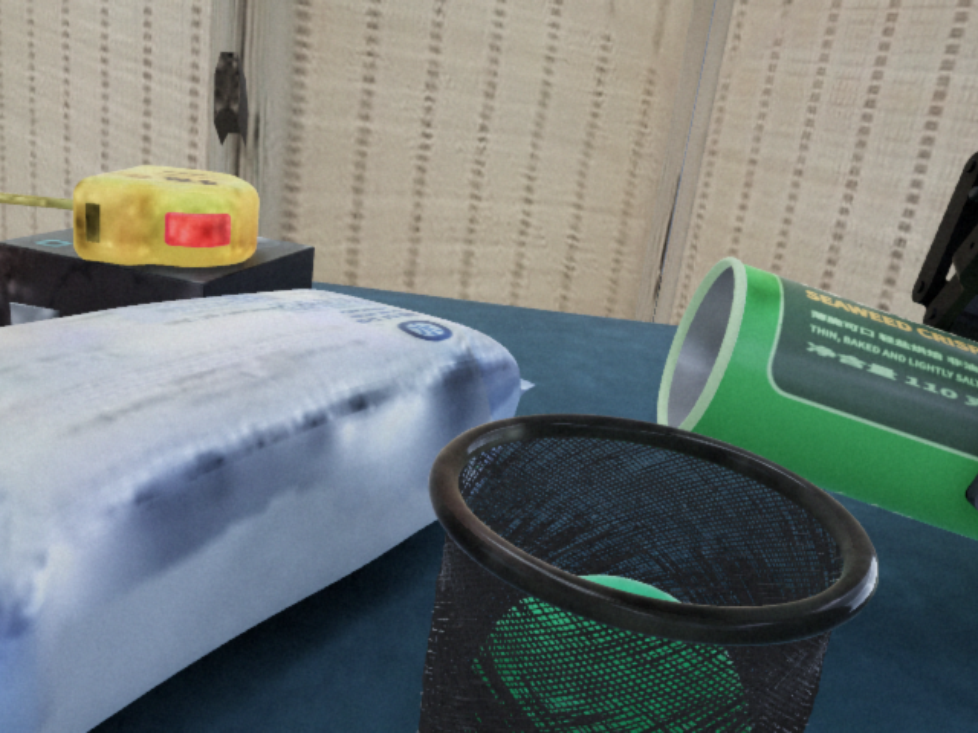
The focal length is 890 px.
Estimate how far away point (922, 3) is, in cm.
70.9
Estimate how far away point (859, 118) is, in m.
0.767
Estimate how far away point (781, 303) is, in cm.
27.4
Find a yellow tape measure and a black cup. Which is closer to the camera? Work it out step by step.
Yellow tape measure: at (187, 232), depth ≈ 36.4 cm
Black cup: at (799, 620), depth ≈ 14.8 cm
Compare the depths: 14.8 < 36.4
Closer to the camera: black cup
